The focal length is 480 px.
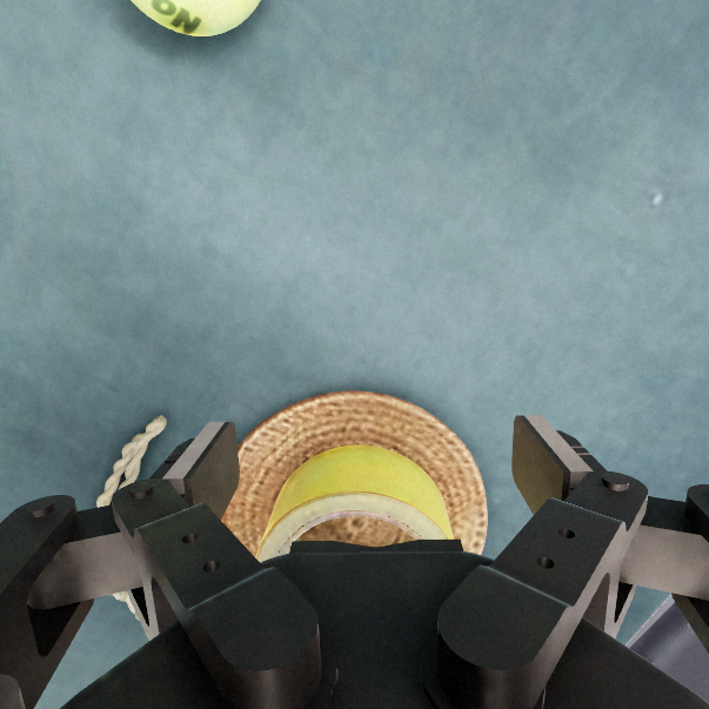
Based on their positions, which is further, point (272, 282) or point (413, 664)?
point (272, 282)

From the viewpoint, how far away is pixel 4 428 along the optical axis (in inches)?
10.80

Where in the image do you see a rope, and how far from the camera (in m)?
(141, 440), 0.264 m

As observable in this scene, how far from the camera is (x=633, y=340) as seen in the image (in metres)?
0.246

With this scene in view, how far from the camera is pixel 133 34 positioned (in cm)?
22.1

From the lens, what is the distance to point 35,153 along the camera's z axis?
0.774 ft

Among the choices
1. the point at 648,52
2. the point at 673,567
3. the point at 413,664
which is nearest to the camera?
the point at 413,664

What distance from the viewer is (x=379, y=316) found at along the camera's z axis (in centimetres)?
24.8

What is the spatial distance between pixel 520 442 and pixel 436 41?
0.609 ft

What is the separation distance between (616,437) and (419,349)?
0.119m

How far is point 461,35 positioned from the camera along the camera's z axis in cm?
21.5

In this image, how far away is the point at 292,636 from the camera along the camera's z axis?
2.21 inches

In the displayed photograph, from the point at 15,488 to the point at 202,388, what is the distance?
0.440 feet

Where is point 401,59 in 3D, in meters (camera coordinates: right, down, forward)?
(0.022, -0.136, 0.218)

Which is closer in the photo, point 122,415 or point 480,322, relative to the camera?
point 480,322

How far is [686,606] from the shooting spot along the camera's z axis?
0.312 ft

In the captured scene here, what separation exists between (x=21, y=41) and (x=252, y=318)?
0.167m

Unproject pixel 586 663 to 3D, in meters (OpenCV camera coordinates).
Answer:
(0.030, 0.039, 0.061)
